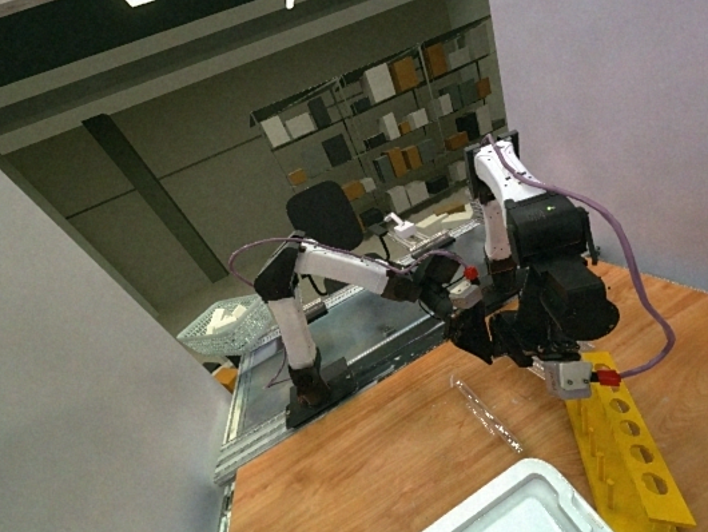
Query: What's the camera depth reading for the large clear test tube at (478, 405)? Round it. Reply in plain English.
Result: The depth of the large clear test tube at (478, 405) is 20 inches.
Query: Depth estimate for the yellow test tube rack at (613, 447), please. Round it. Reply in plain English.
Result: The z-distance from the camera to the yellow test tube rack at (613, 447) is 14 inches.
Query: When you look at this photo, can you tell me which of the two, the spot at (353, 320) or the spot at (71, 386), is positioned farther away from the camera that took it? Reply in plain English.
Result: Comparing the spot at (353, 320) with the spot at (71, 386), the object at greater depth is the spot at (353, 320).
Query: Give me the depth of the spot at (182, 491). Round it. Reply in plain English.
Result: From the lens, the spot at (182, 491) is about 25 inches away.
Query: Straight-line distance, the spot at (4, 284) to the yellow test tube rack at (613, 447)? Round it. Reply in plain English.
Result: The estimated distance from the yellow test tube rack at (613, 447) to the spot at (4, 284) is 41 inches.
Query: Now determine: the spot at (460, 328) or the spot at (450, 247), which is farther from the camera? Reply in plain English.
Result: Comparing the spot at (450, 247) and the spot at (460, 328), the more distant object is the spot at (450, 247).
